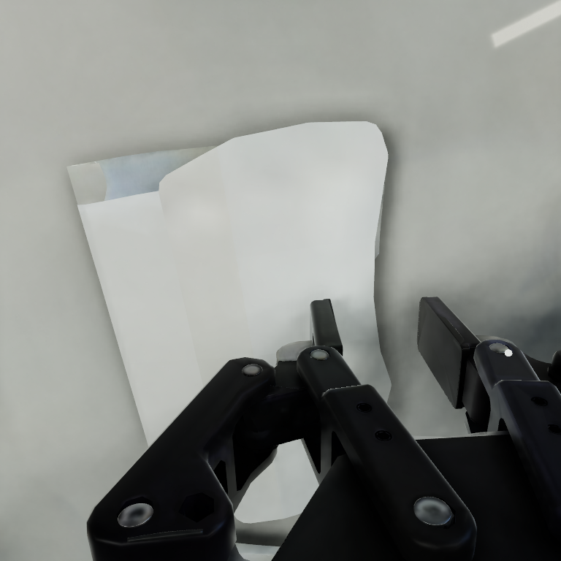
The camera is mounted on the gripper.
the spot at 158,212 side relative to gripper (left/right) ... left
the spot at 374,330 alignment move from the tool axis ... 0.3 centimetres to the right, 0.8 centimetres down
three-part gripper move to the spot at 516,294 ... 6.3 centimetres to the right, 0.2 centimetres up, 1.9 centimetres forward
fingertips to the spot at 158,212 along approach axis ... 1.0 centimetres
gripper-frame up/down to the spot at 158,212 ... 3.9 centimetres up
